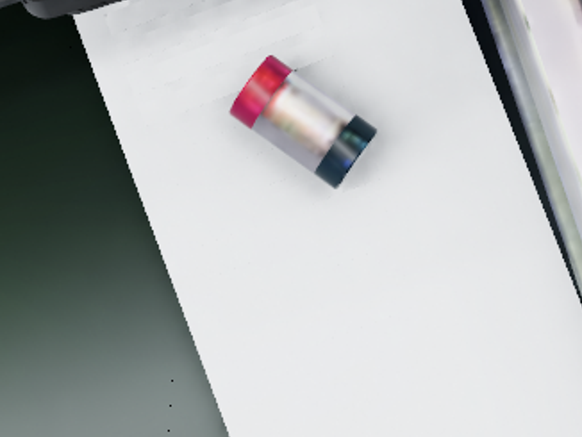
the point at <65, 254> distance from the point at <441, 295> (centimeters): 9.7
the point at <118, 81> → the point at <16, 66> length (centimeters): 2.7
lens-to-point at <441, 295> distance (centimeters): 74.7
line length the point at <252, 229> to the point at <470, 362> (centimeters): 6.5
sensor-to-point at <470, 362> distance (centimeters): 74.5
